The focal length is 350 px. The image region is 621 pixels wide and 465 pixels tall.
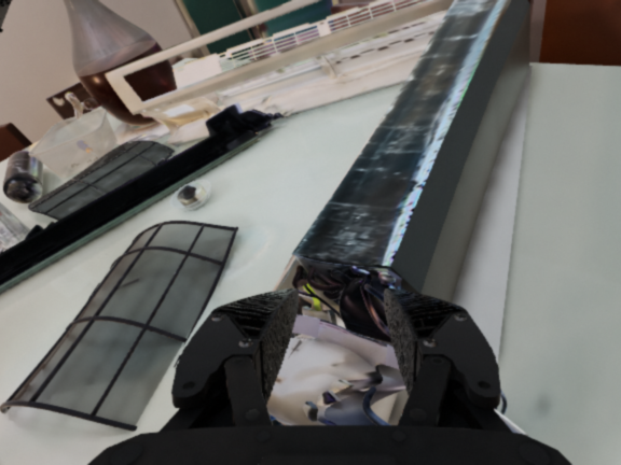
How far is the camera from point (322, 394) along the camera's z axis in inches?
9.96

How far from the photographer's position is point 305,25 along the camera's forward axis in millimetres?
972

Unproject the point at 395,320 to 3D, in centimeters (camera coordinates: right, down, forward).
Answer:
(3.8, 3.9, 15.4)

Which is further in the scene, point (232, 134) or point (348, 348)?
point (232, 134)

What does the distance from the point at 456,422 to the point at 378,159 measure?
0.323 meters

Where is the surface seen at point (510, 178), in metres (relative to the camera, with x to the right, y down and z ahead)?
(0.294, -0.079, 0.492)

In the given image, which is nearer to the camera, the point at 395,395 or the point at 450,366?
the point at 450,366

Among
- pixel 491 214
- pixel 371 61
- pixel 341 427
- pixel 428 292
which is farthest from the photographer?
pixel 371 61

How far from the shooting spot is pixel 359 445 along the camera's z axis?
0.196 feet

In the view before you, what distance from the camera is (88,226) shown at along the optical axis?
2.468 ft

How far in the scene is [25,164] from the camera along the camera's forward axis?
3.327 ft

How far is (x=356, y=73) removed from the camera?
3.097 ft

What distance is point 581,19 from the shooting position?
0.795m

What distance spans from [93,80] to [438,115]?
0.988m

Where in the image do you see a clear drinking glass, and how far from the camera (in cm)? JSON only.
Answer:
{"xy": [0, 231], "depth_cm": 74.7}

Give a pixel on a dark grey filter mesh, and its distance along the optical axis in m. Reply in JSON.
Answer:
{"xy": [182, 282], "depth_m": 0.533}

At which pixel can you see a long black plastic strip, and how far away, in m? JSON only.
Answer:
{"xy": [233, 131], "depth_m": 0.833}

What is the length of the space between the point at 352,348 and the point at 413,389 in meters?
0.185

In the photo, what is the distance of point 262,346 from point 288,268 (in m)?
0.296

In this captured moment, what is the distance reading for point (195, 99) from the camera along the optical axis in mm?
899
